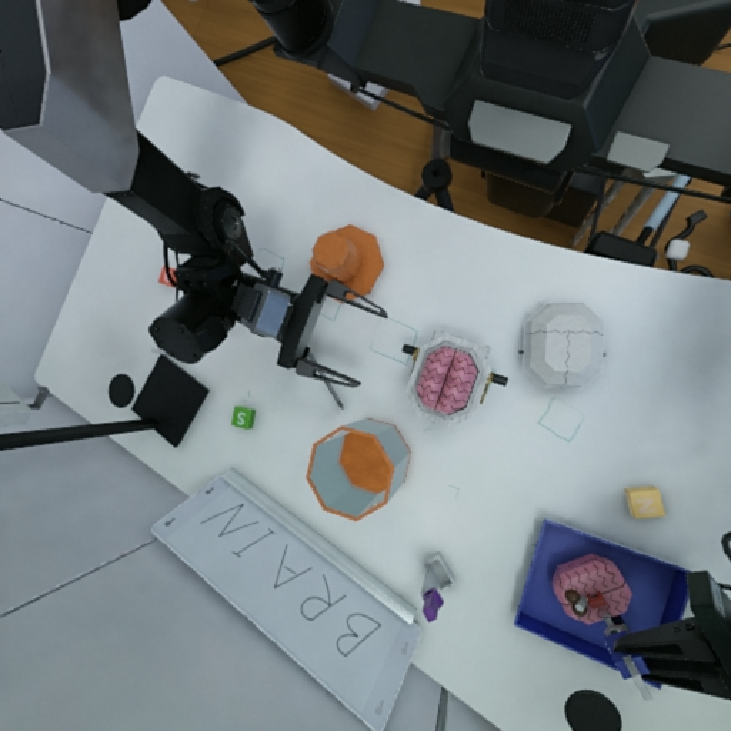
The range from the camera to the white board seen at x=263, y=571 is 49.4 cm.
The direct distance between the white board seen at x=263, y=571 and the jar seen at x=343, y=484 works out to 14.7 cm.
The camera is separated from the skullcap seen at x=558, y=337 by 42.5 cm.
Judging by eye, the black stand seen at x=167, y=399 is 62.5 cm from the camera.
The additional distance from the camera to the jar seen at x=343, y=484, beyond the brain seen at x=454, y=376, is 10.1 cm.
Out of the point at x=197, y=351 and the point at x=276, y=538, the one further from the camera is the point at x=276, y=538.
Measured from the camera, the farther of the point at x=623, y=277 and the point at x=84, y=413 is the point at x=84, y=413.
The range from the camera to the point at x=690, y=313 is 43.4 cm.
